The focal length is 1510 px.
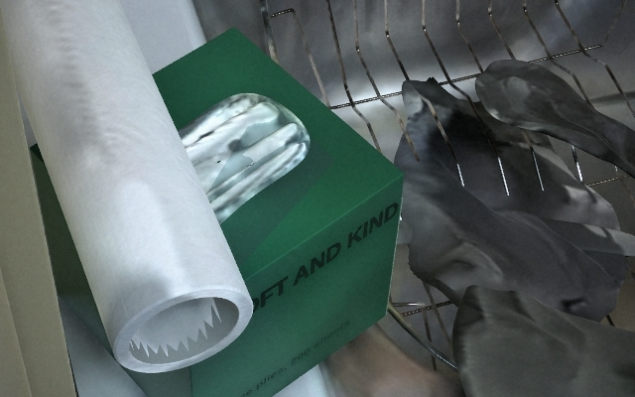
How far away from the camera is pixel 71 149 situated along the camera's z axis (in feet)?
2.039

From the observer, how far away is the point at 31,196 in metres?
0.400

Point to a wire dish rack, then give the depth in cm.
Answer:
(266, 23), 91.4 cm

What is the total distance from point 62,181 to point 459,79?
18.31 inches

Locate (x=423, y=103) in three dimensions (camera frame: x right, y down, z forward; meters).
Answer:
(0.070, -0.063, 1.009)

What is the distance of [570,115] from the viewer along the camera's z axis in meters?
0.956

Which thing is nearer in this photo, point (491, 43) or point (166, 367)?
point (166, 367)

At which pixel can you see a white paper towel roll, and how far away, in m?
[69,49], 0.649 m

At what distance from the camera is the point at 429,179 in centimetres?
95.2

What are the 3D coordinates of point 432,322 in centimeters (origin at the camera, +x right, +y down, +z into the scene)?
(7.6, 8.2, 100.3)

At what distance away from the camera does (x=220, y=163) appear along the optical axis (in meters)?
0.677

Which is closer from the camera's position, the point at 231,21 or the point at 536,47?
the point at 231,21

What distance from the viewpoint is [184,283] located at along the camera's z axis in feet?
1.876

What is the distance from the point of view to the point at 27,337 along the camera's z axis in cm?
45.3

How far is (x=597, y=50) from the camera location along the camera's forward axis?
1.156 m

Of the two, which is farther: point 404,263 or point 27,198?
point 404,263

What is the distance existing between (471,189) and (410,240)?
0.058 metres

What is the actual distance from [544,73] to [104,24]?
39.7 centimetres

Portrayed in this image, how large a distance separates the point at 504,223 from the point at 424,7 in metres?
0.196
